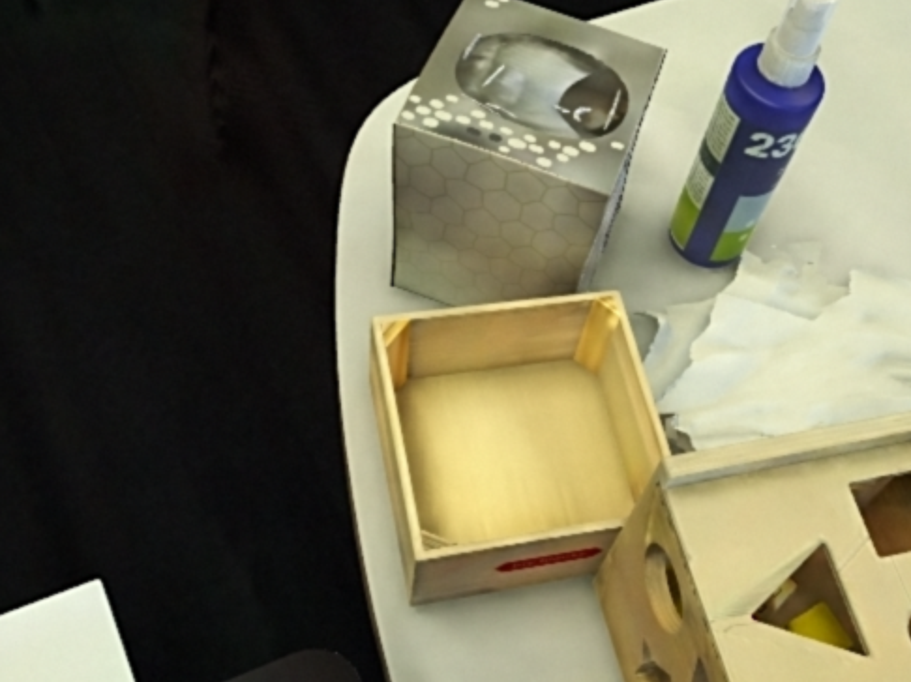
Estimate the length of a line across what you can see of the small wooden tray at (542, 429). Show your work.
Actual span ≈ 14.4 cm
Opposite edges: (499, 303), (549, 582)
Apparent span = sqrt((549 - 499)^2 + (582 - 303)^2) = 283 px
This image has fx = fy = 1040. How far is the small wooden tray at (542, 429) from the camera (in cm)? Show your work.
Depth = focal length * actual span / apparent span = 1040 * 14.4 / 283 = 52.9 cm
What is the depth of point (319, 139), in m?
1.64
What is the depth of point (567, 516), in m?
0.55
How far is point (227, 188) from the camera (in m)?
1.56
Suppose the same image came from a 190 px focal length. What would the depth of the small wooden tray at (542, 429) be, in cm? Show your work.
Depth = focal length * actual span / apparent span = 190 * 14.4 / 283 = 9.7 cm
